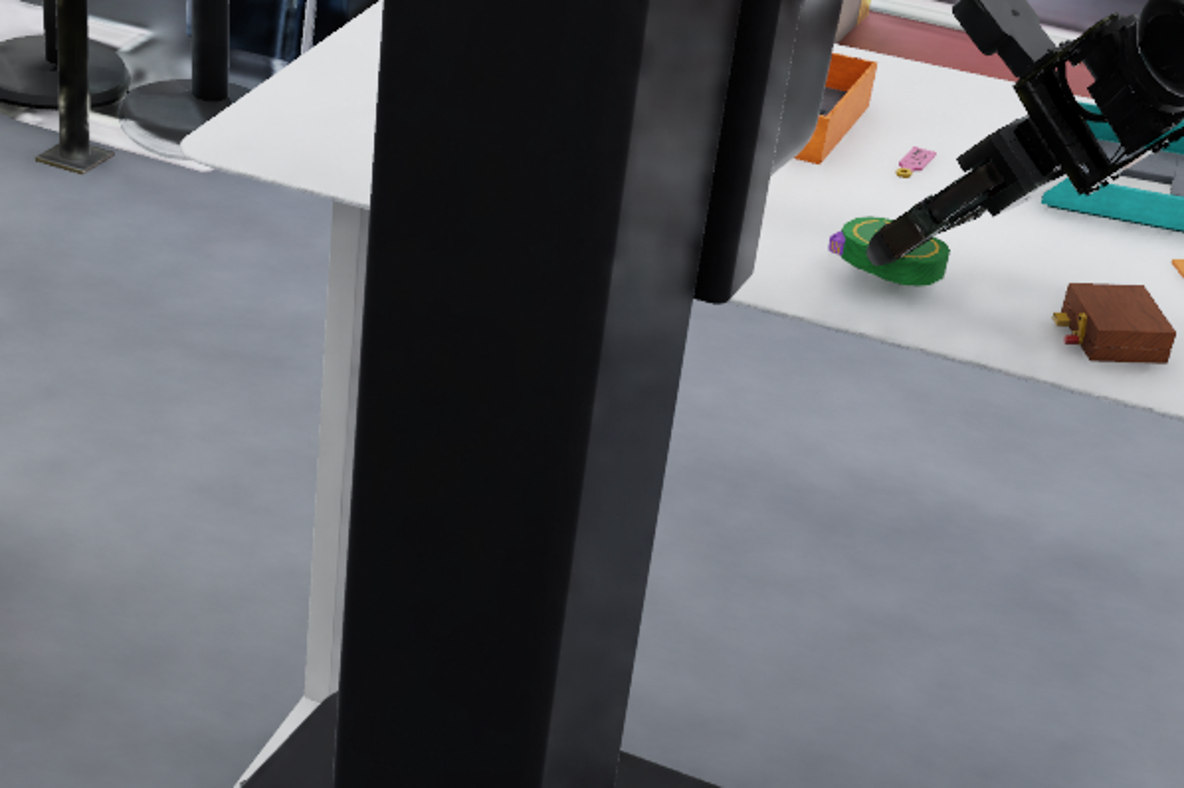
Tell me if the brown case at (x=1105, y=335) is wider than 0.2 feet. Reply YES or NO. YES
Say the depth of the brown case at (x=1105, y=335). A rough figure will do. Maybe 6 feet.
